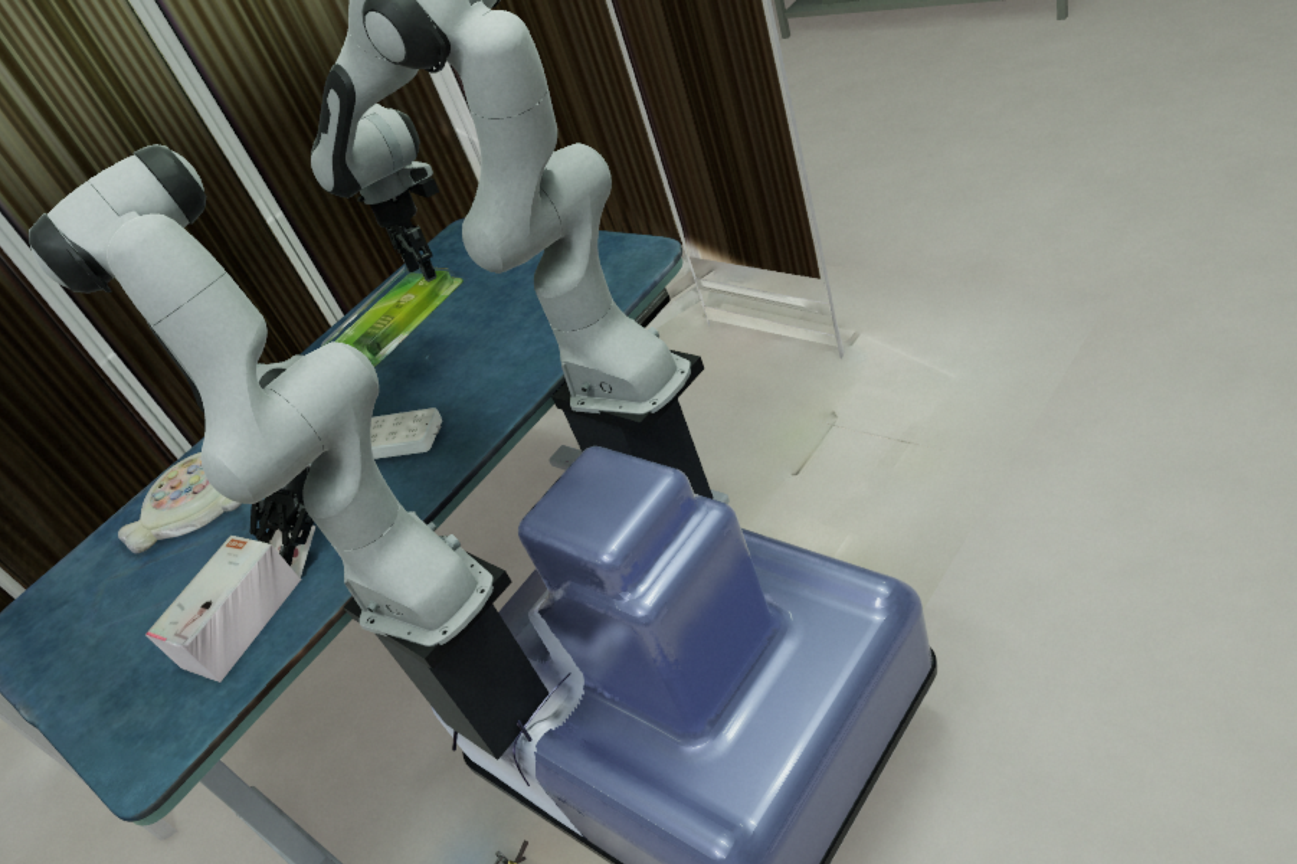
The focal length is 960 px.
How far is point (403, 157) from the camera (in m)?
1.584
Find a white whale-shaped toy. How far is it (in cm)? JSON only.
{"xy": [167, 500], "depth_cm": 181.1}
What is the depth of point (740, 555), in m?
1.465
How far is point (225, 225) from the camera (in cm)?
223.8
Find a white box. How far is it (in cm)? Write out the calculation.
Position in the image: (202, 618)
Endpoints: (207, 562), (271, 617)
Size in the image = √((271 − 207)² + (617 − 562)²) = 84 px
Physical size ≈ 13.7 cm
Depth = focal length × physical size / size in the image = 960 × 13.7 / 84 = 156.6 cm
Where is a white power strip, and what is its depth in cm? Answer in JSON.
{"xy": [408, 441], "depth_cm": 170.4}
